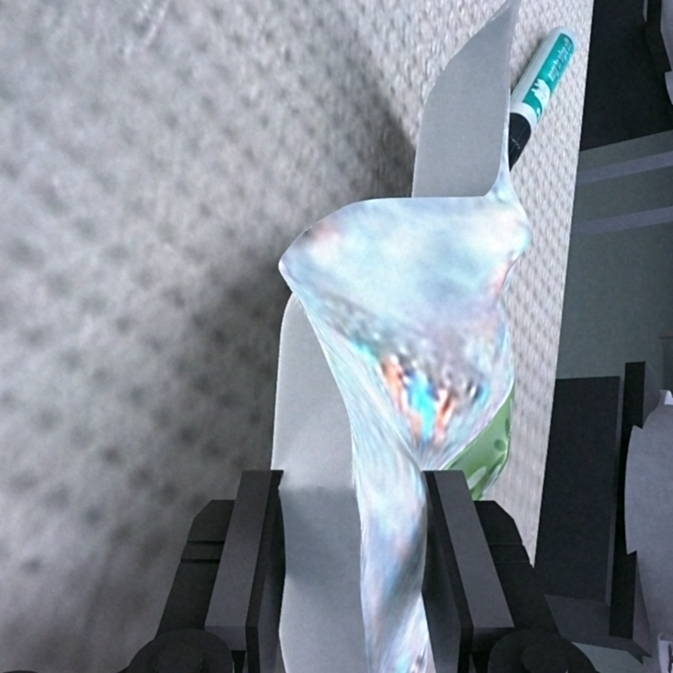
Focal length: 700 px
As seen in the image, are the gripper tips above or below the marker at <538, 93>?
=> below
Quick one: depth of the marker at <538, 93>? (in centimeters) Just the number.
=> 30.7
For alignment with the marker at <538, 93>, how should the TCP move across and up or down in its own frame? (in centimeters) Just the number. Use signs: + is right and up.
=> (+8.6, +5.4)
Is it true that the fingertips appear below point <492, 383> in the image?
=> yes
